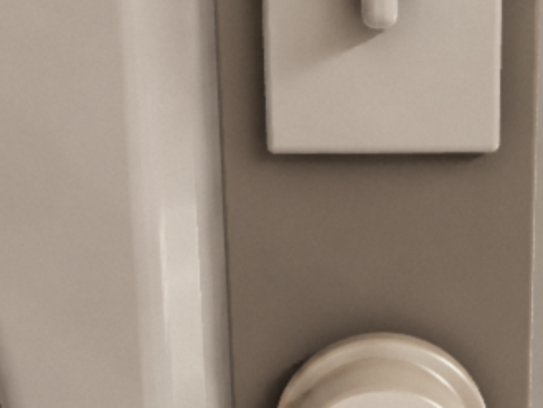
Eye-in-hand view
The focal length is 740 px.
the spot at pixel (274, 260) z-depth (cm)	16.9
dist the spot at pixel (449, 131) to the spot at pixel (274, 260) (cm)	4.9
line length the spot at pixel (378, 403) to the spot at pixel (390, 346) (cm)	1.5
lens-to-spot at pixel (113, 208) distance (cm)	15.7
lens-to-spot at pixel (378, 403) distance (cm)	15.1
